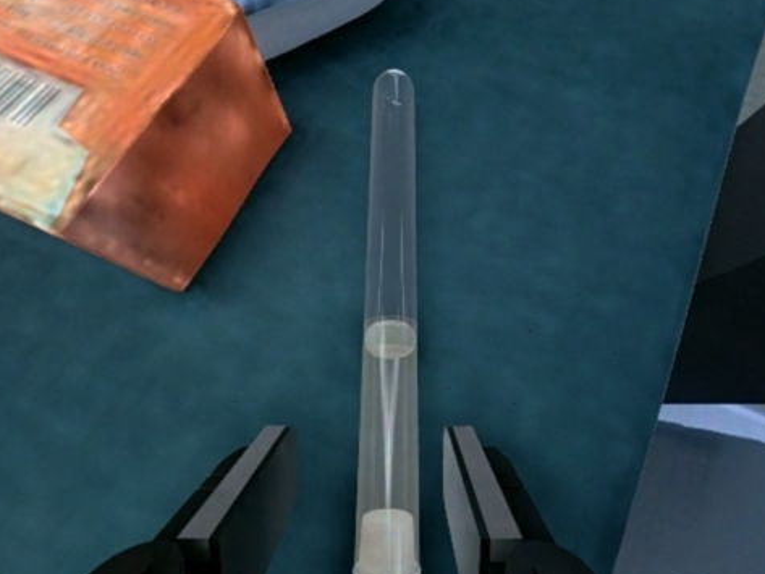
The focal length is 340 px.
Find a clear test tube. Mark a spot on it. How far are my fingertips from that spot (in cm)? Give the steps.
Where the fingertips would meet: at (368, 471), depth: about 8.5 cm
Clear test tube: at (380, 531), depth: about 9.2 cm
Ahead = object depth - fingertip depth = 9.2 - 8.5 = 0.7 cm
Right of the fingertips: about 0.3 cm
Down from the fingertips: about 2.0 cm
Straight-line distance = sqrt(ahead^2 + right^2 + down^2) = sqrt(0.7^2 + 0.3^2 + 2.0^2) = 2.1 cm
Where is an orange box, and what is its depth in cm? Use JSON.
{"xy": [55, 135], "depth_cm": 9.1}
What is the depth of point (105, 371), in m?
0.124
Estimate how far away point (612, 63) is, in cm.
16.8
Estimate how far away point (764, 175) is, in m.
0.189
